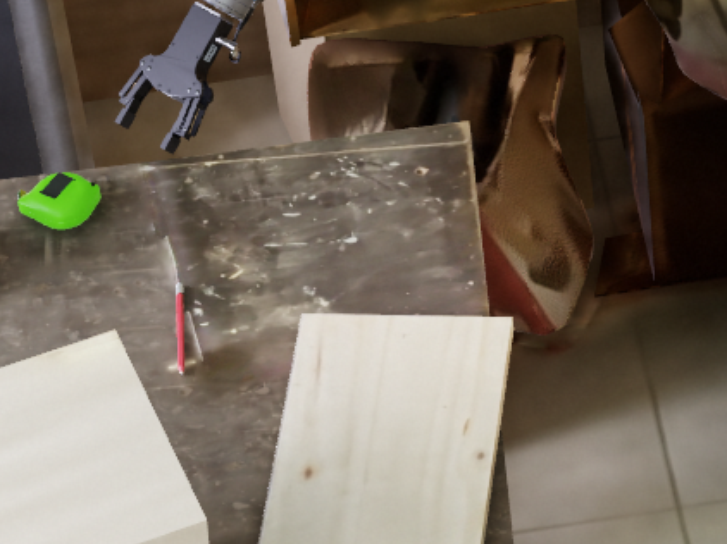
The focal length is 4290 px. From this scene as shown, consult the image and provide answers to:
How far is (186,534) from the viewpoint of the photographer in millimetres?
3873

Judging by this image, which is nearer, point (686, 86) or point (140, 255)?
point (140, 255)

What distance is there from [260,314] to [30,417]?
394 millimetres

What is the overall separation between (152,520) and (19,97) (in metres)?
1.04

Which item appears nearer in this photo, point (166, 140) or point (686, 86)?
point (166, 140)

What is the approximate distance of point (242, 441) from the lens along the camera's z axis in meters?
4.18

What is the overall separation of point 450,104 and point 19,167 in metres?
0.67

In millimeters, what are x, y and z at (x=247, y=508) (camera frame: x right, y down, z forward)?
(-112, 227, 4118)

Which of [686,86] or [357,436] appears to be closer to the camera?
[357,436]

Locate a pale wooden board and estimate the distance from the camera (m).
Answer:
(397,383), 4.196 m

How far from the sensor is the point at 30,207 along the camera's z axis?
14.499 ft

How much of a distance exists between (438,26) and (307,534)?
143.9cm

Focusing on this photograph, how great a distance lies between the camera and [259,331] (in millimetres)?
4291

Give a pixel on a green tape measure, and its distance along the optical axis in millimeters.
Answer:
(54, 202), 4408 millimeters

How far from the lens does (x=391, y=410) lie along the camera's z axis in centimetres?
416.9

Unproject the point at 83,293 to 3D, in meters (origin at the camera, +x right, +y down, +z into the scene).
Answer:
(-0.284, 0.022, 4.355)

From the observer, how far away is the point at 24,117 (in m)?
4.83

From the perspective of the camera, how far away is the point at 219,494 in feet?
13.57

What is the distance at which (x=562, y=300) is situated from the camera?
5461mm
